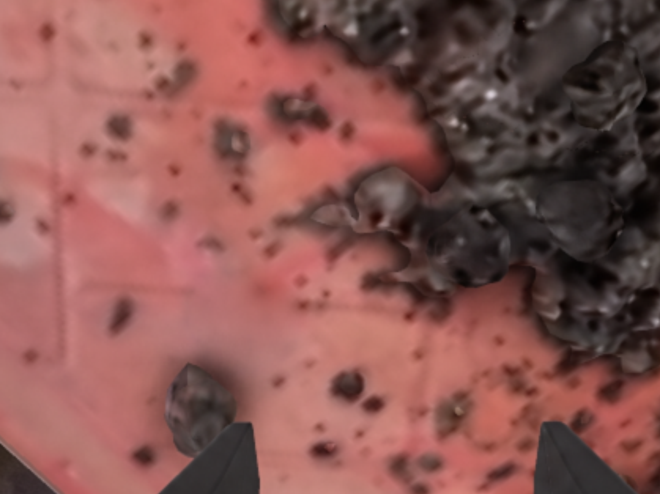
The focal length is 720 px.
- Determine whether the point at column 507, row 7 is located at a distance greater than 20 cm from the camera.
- no
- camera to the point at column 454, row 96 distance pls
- 16.1 cm
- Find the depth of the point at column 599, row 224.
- 15.5 cm
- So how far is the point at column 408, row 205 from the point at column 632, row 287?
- 5.7 cm
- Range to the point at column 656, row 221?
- 16.2 cm
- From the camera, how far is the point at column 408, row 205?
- 17.0 cm
